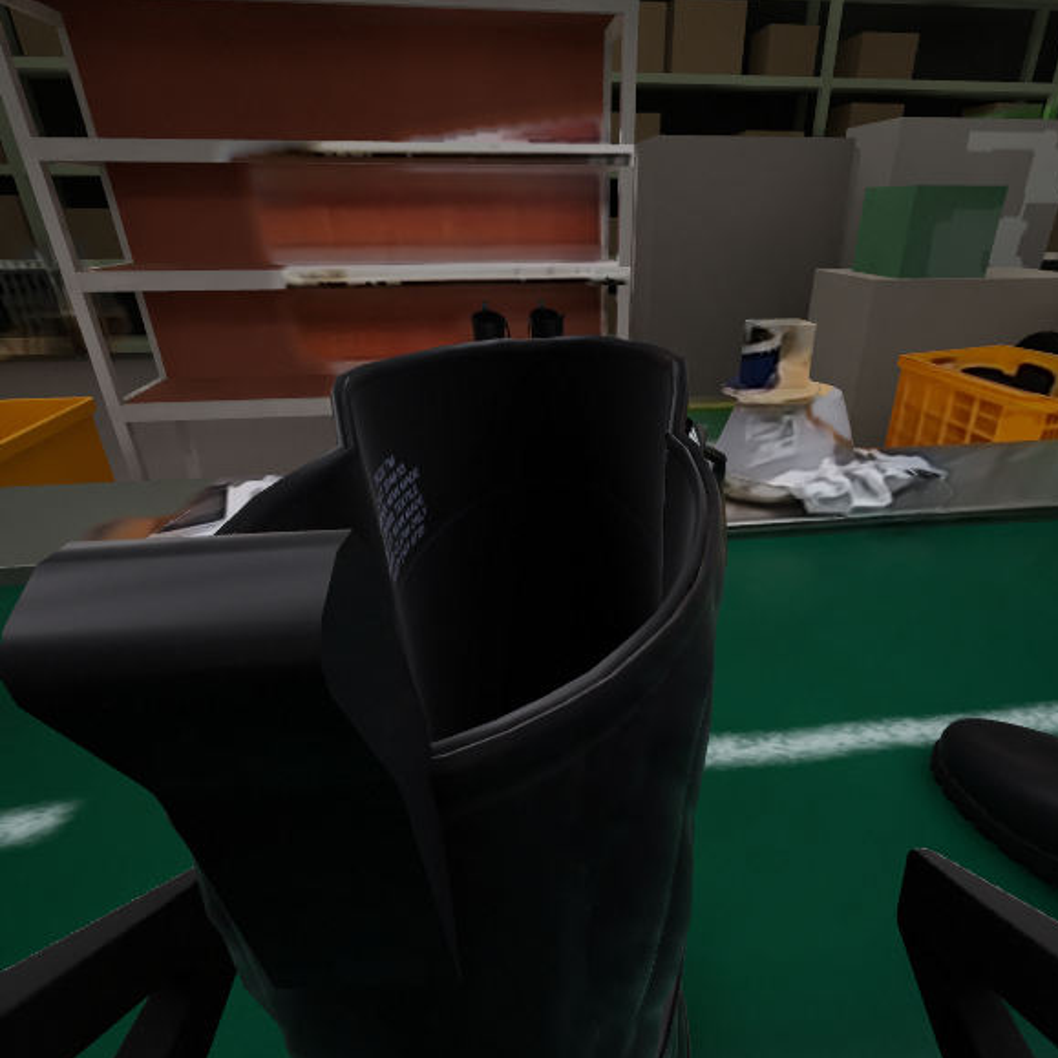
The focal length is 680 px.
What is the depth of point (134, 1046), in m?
0.085
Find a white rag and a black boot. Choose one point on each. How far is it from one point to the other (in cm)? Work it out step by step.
White rag: at (872, 479), depth ≈ 81.9 cm
Black boot: at (417, 728), depth ≈ 3.3 cm
Difference across the image ≈ 37.9 cm
Depth difference = 81.9 − 3.3 = 78.6 cm
Distance = √(difference across the image² + depth difference²) = √(37.9² + 78.6²) = 87.3 cm
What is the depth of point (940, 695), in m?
0.558
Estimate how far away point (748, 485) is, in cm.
88.5
